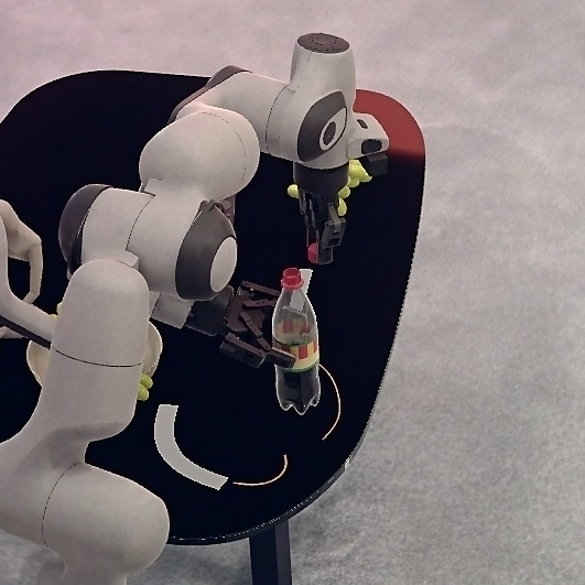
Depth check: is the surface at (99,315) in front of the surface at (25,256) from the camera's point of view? Yes.
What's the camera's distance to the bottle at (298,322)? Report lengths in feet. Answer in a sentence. The bottle at (298,322) lies at roughly 12.7 feet from the camera.
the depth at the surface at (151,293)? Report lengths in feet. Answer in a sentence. The depth of the surface at (151,293) is 12.4 feet.
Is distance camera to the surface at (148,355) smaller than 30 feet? Yes.
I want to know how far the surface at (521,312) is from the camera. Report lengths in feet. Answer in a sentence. Looking through the camera, the surface at (521,312) is about 15.6 feet away.
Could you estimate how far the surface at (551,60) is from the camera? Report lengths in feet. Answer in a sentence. From where the picture was taken, the surface at (551,60) is about 17.6 feet away.
